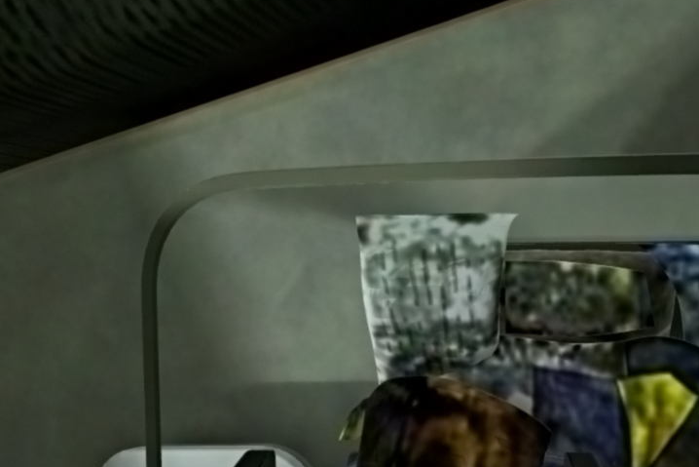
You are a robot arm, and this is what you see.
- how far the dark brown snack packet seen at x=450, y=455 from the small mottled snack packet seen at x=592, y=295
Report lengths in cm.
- 6.7 cm
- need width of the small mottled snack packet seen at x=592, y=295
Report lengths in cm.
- 2.3 cm
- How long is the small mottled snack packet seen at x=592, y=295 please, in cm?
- 4.6 cm
